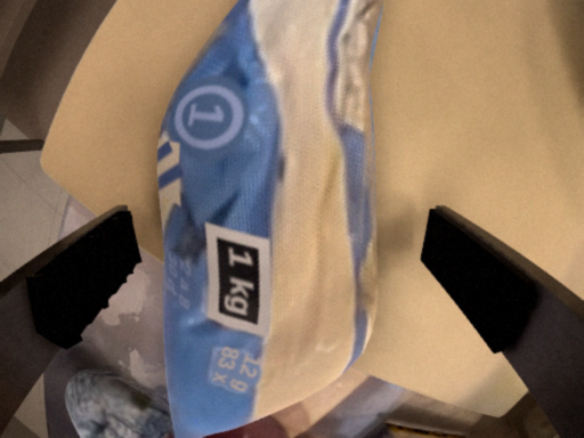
Operator: If I drew a straight line from the surface at [183, 339] to the surface at [244, 67], how long would it be in cm? Reply in plain English.
Robot: About 9.3 centimetres.
Operator: Depth reading at the surface at [436, 145] in cm? Reply in plain English.
Robot: The depth is 9.5 centimetres.
Operator: Estimate the camera's range to the surface at [209, 243]. Give it in cm. Reply in plain English.
Robot: It's 8.1 centimetres away.
Operator: Checking: how far is the surface at [123, 110] from my camera right now in cm? Reply in plain English.
Robot: Around 9.1 centimetres.
